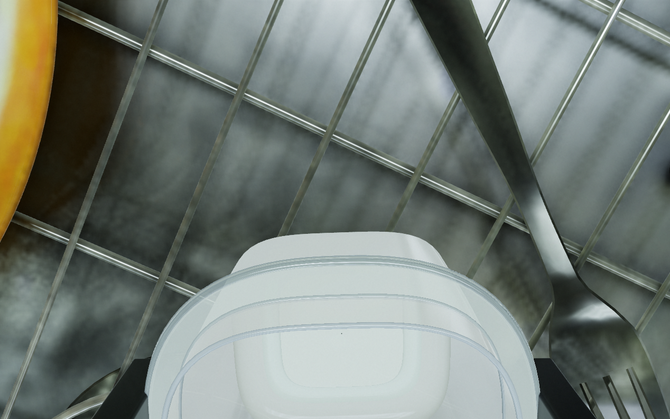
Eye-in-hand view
How far does the camera sit from the sink grid at pixel x=462, y=194?
Answer:
194 mm.
What's the range from the camera to pixel x=399, y=30?
Answer:
202 mm.
Which is farther away in this picture, pixel x=39, y=152 or the fork at pixel x=599, y=345?
Answer:
Pixel x=39, y=152.
